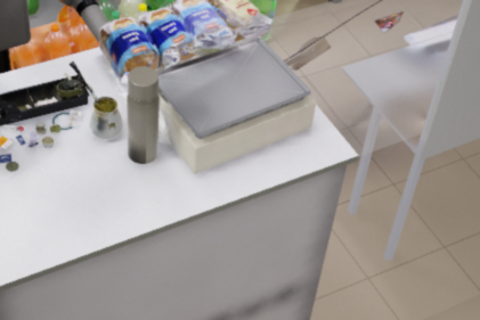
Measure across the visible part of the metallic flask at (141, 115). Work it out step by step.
True size ≈ 7.4 cm
Endpoints: (126, 115), (159, 115)
Size in pixels = 159 - 126 = 33 px
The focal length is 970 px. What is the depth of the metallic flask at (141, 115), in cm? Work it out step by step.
Distance from the camera = focal length · true size / size in pixels = 970 · 7.4 / 33 = 217.5 cm
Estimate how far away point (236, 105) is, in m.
2.34
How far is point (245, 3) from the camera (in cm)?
260.0
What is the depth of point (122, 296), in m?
2.37
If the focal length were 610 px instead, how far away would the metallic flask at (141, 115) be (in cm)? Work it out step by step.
Distance from the camera = focal length · true size / size in pixels = 610 · 7.4 / 33 = 136.8 cm
